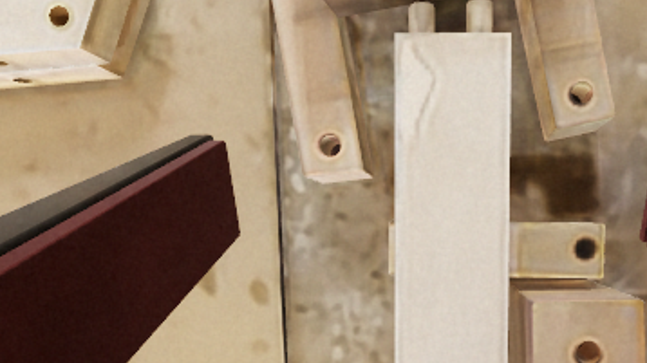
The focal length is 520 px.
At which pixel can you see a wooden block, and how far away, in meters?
(557, 56), 0.210 meters

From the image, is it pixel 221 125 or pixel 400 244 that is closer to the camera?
pixel 400 244

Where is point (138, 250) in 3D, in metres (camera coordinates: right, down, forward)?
(-0.026, 0.011, 0.081)

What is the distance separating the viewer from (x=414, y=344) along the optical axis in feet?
0.622

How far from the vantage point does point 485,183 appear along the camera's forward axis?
7.48 inches

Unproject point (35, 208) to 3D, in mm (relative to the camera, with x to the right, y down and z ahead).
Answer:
(-35, 4, 74)

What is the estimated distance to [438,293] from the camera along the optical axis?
0.622ft

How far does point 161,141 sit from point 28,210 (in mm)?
204

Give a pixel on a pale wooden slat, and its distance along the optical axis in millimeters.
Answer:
(458, 271), 189 millimeters

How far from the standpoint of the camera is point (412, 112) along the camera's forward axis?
19.8 centimetres

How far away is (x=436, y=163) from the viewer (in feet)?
0.637

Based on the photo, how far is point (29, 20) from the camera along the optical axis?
245mm

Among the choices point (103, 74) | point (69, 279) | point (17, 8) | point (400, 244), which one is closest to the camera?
point (69, 279)

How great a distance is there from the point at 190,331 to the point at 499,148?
0.171 meters

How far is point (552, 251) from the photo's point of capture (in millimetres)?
202

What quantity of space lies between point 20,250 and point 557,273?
191mm

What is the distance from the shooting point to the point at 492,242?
0.614ft

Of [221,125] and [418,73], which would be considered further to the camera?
[221,125]
